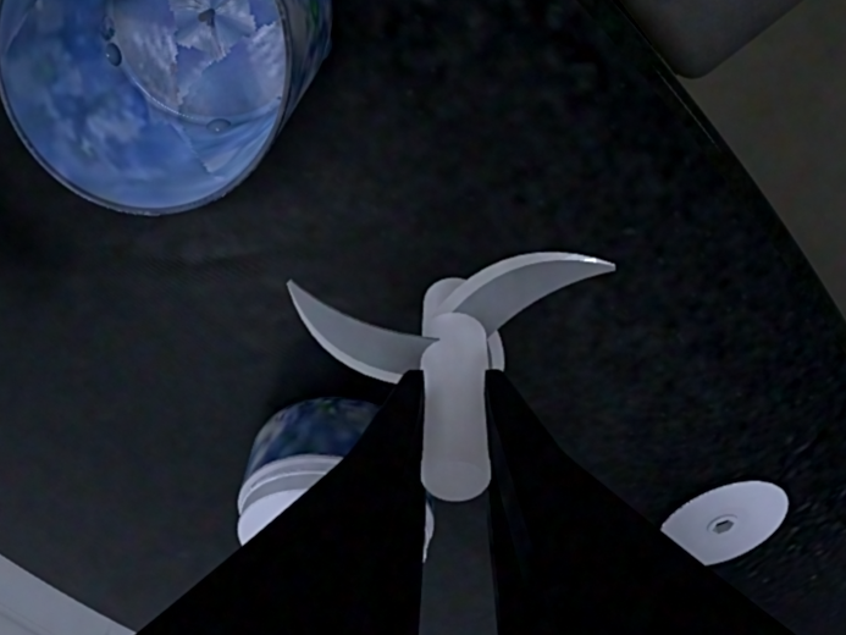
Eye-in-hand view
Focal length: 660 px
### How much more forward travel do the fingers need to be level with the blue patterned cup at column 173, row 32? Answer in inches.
5.2 in.

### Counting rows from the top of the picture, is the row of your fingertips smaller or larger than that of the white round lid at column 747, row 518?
Smaller.

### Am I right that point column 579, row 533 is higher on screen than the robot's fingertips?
No.

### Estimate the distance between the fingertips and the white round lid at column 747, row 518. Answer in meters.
0.322 m.

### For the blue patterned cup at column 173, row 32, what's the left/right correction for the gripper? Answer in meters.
0.096 m to the left.

